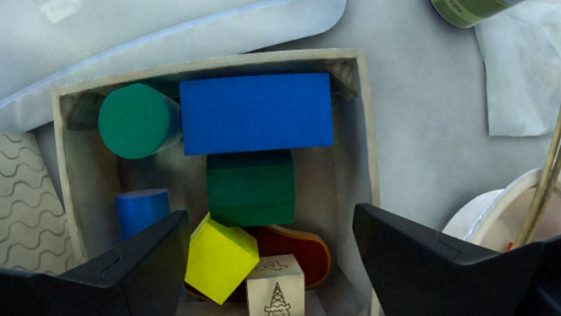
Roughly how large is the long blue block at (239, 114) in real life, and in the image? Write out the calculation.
Actual span ≈ 5.9 cm
Edge pixels: (181, 118), (331, 108)
Span in pixels = √((331 − 181)² + (118 − 108)²) = 150 px
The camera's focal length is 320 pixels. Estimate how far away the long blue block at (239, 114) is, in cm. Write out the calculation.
Distance = focal length × actual span / span in pixels = 320 × 5.9 / 150 = 12.6 cm
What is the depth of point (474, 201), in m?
0.17
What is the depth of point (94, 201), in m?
0.14
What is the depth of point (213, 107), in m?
0.12
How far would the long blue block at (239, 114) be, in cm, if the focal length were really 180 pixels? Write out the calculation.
Distance = focal length × actual span / span in pixels = 180 × 5.9 / 150 = 7.1 cm
